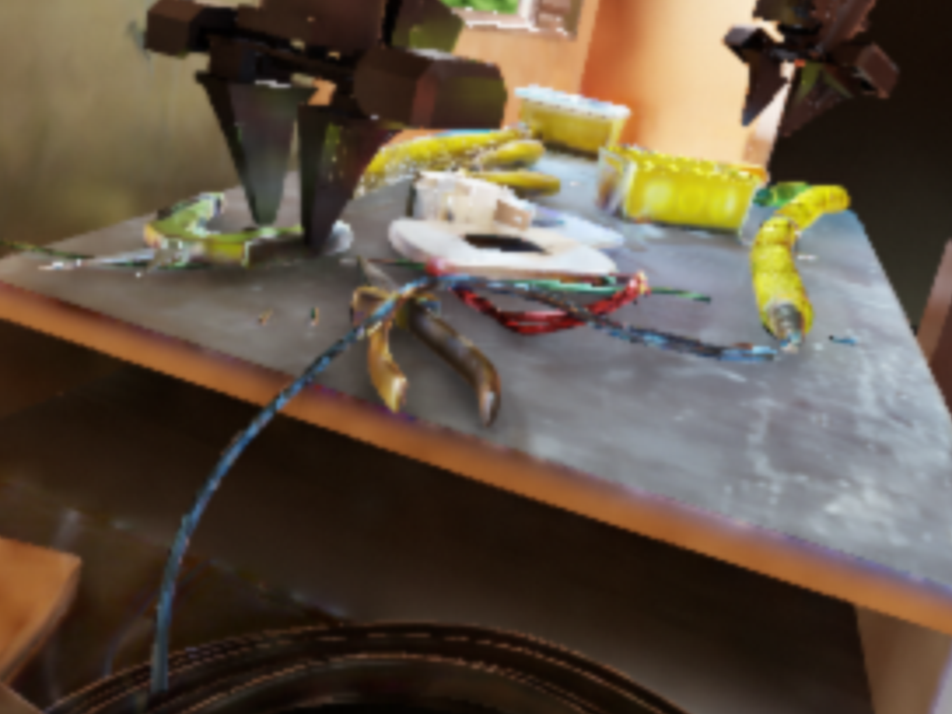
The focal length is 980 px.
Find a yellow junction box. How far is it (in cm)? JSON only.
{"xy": [635, 183], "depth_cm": 71.7}
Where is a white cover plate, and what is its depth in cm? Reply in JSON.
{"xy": [432, 239], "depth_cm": 52.3}
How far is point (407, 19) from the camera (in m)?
0.453
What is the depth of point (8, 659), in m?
0.294
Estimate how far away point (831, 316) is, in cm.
56.8
